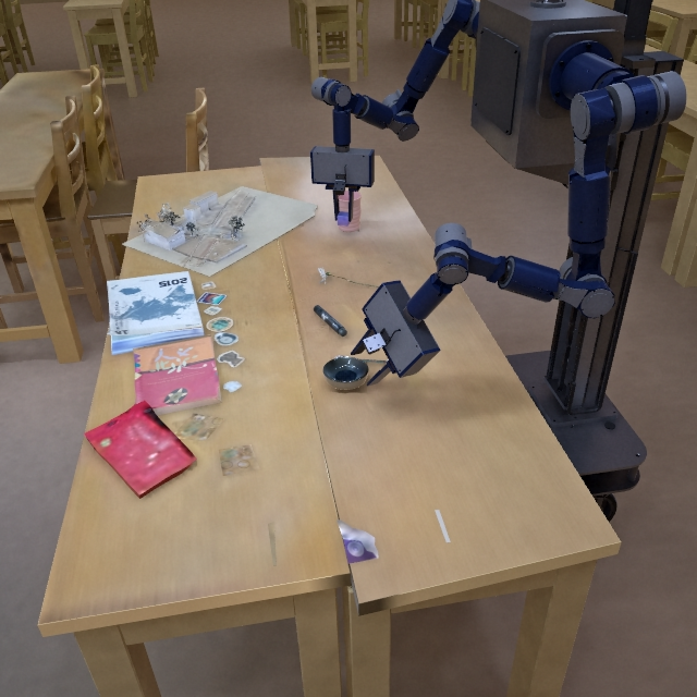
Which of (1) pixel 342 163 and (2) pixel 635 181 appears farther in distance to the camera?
(1) pixel 342 163

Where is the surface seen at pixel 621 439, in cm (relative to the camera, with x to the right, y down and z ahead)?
(71.4, 23.8, 182.1)

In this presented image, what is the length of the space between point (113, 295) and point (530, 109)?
1043 millimetres

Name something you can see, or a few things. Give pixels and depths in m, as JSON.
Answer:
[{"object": "dark bowl", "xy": [343, 378], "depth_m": 1.425}, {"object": "white book", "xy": [166, 314], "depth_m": 1.622}, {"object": "small clear plastic packet", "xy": [240, 455], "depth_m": 1.266}, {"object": "red packet", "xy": [138, 453], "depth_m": 1.262}]

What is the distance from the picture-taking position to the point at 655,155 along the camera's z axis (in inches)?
59.42

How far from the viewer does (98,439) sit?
1294mm

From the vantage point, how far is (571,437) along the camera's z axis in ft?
6.014

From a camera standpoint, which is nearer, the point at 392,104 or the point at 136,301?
the point at 136,301

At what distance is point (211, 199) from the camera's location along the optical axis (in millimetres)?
2169

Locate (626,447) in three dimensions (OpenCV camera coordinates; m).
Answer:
(0.719, 0.255, 1.797)

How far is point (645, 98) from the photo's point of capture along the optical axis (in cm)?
104.7

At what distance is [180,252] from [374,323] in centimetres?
85.7

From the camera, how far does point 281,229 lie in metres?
2.045

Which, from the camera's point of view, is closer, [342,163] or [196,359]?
[196,359]

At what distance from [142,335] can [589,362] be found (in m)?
1.099

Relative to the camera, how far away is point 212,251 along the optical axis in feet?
6.326

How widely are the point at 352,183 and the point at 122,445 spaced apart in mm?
867

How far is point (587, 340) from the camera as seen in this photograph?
1.733 meters
